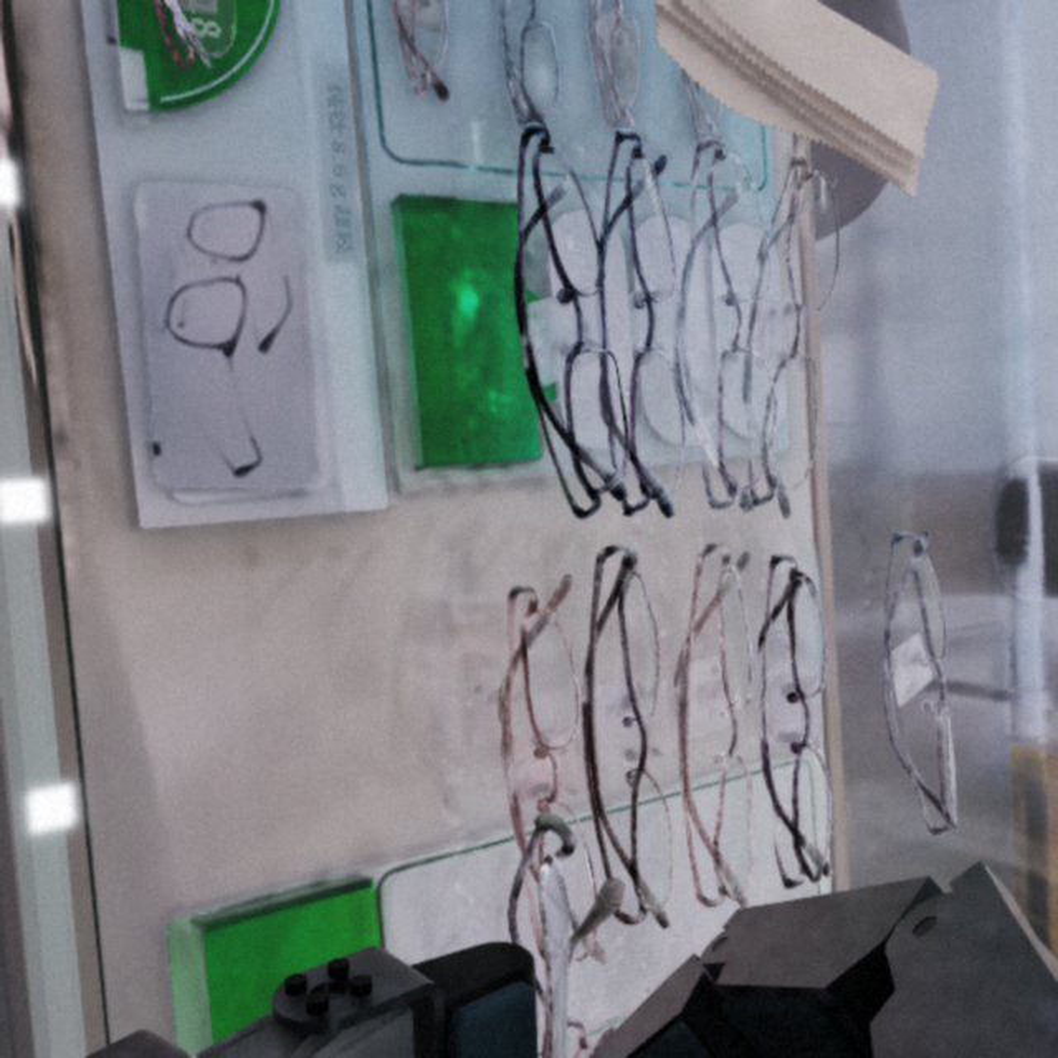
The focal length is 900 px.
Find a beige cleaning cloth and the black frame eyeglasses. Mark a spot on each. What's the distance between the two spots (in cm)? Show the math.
Beige cleaning cloth: pixel (857, 71), depth: about 36.8 cm
Black frame eyeglasses: pixel (581, 361), depth: about 30.7 cm
Difference in the image plane: about 17.5 cm
Depth difference = 36.8 - 30.7 = 6.1 cm
Distance = sqrt(difference in the image plane^2 + depth difference^2) = sqrt(17.5^2 + 6.1^2) = 18.5 cm
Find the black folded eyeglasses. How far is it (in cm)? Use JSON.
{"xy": [786, 724], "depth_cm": 37.2}
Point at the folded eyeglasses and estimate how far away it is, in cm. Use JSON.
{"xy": [562, 936], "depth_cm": 17.9}
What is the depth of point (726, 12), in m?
0.34
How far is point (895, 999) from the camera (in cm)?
11.1
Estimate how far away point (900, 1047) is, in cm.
10.2
